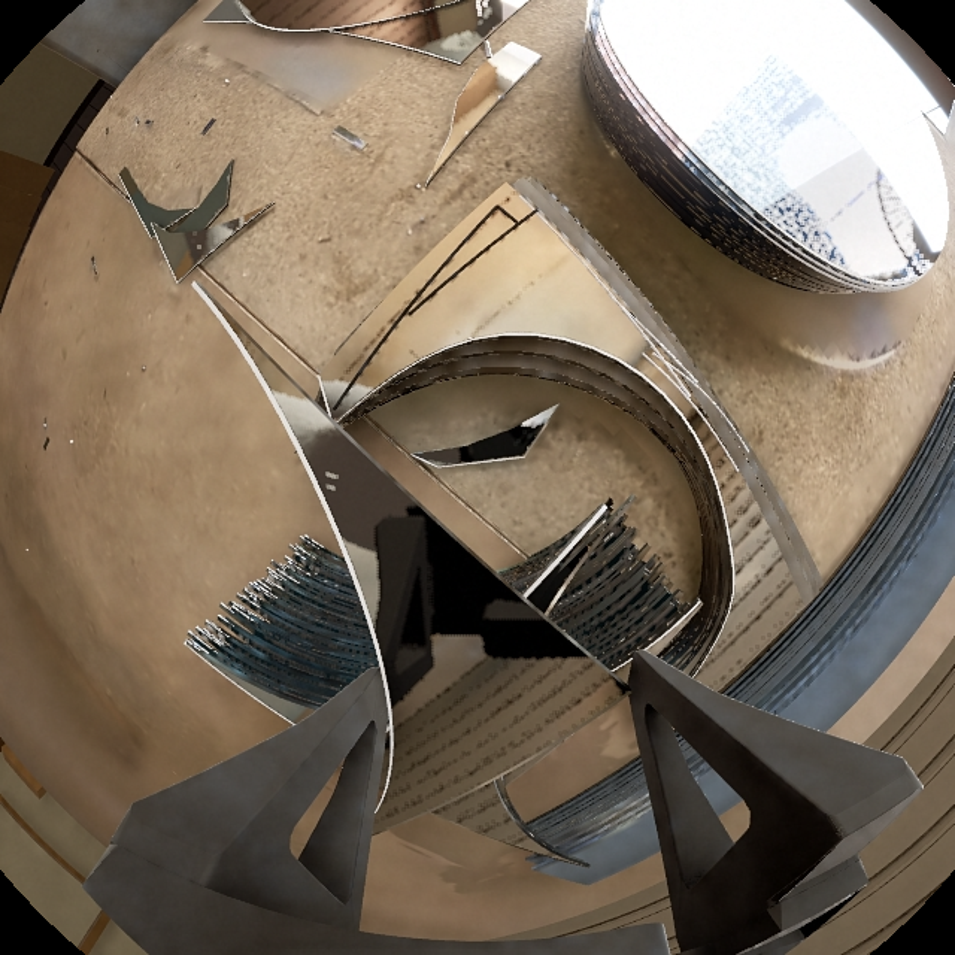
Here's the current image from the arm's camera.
### After going 400 mm forward, am I still short of the mirror scrap at pixel (512, 67)?
no

### Estimate the straight-line distance from the gripper tips to the flat angled scrap at pixel (154, 212). (Unit: mm)
415

### how far left right up down to get on the mirror scrap at pixel (512, 67)
(Unit: mm) Positive means left and up.
(-14, 299)

